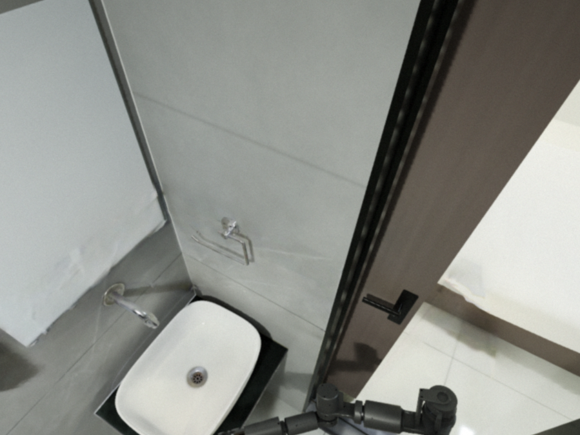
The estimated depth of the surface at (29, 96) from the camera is 24.1 inches.
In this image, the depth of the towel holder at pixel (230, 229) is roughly 36.8 inches.
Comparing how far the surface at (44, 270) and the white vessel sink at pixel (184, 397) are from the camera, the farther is the white vessel sink at pixel (184, 397).
